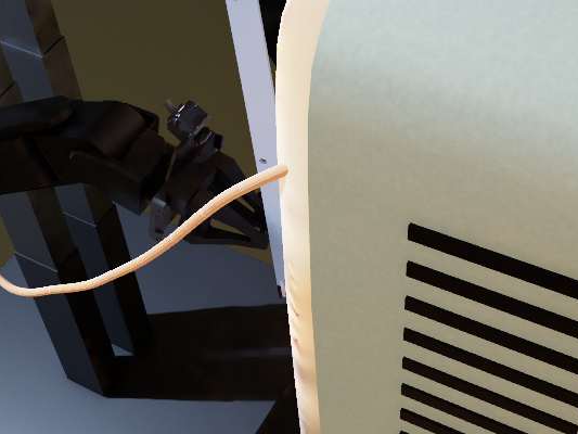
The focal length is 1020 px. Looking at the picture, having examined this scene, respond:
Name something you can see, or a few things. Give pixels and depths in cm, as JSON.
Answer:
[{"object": "beige power cord", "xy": [253, 184], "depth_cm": 48.0}]

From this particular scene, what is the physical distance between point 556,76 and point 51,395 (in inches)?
58.54

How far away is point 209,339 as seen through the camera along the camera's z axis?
1781mm

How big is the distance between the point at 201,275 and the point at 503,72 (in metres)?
1.525

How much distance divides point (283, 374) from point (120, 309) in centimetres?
29.7

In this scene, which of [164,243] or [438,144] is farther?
[164,243]

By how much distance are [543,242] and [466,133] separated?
56mm

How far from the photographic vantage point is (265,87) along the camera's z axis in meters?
0.786

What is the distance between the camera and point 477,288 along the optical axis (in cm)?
44.2

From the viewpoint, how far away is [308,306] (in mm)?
523

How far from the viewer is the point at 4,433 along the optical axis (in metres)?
1.683

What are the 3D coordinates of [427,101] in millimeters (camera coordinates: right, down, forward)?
(53, -44, 388)

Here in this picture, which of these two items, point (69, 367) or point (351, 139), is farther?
point (69, 367)

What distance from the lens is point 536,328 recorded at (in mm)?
445

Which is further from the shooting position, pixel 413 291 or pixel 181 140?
pixel 181 140

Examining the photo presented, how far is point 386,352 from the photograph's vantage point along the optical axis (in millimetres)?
518

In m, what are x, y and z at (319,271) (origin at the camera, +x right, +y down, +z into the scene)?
(0.015, 0.027, 0.495)

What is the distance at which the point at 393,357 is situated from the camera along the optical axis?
0.519m
